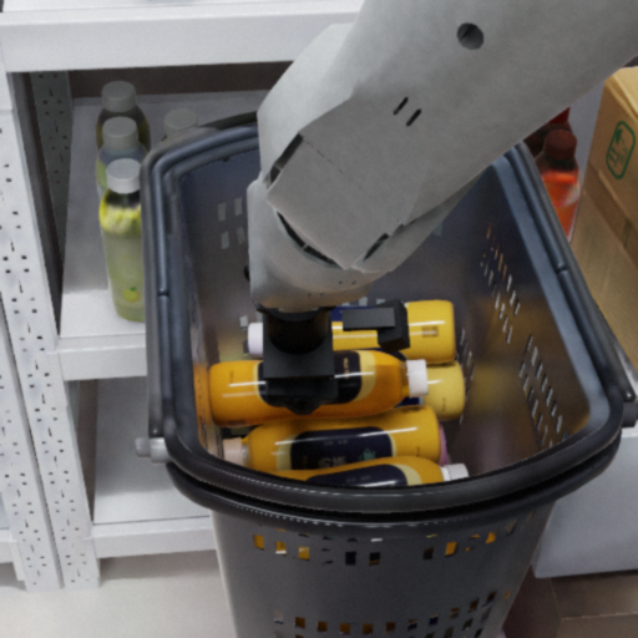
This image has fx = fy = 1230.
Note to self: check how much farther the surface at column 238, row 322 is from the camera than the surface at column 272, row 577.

approximately 12.4 inches

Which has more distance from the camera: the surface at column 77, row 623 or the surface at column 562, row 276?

the surface at column 77, row 623

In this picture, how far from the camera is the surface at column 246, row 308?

approximately 52.5 inches

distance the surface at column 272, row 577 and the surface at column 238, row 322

approximately 15.0 inches

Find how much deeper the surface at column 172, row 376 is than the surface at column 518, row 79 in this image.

approximately 20.2 inches

